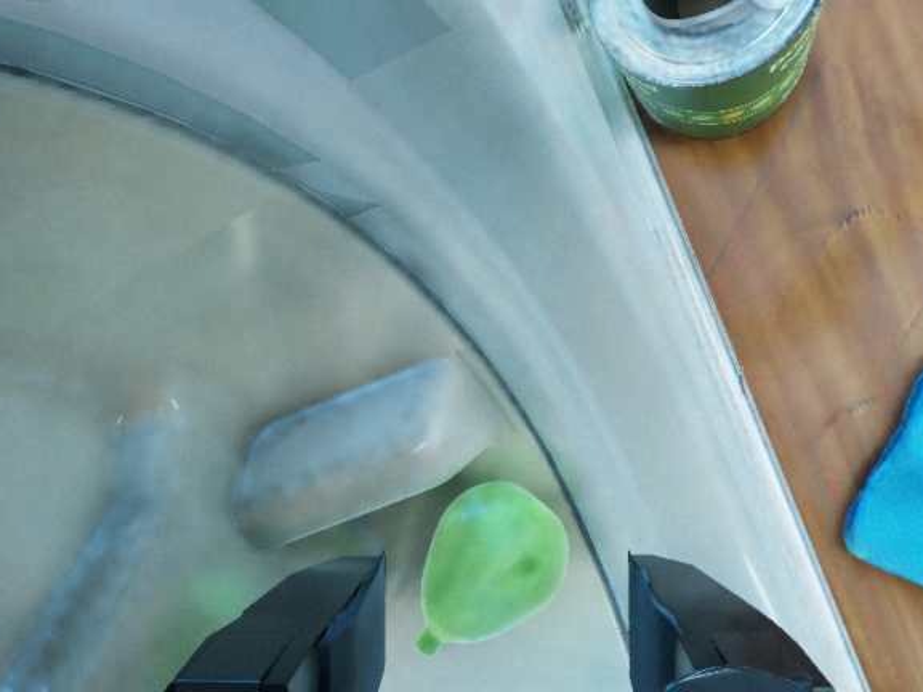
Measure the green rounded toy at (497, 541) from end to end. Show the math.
Real size ≈ 3.7 cm
Edges: (487, 638), (504, 482)
Apparent size = √((504 - 487)² + (638 - 482)²) = 157 px
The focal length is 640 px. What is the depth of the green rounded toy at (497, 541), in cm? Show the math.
Depth = focal length · real size / apparent size = 640 · 3.7 / 157 = 15.1 cm
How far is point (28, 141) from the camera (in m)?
0.086
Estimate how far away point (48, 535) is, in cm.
14.0
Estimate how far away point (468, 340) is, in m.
0.159
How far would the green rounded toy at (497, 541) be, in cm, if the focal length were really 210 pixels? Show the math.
Depth = focal length · real size / apparent size = 210 · 3.7 / 157 = 4.9 cm
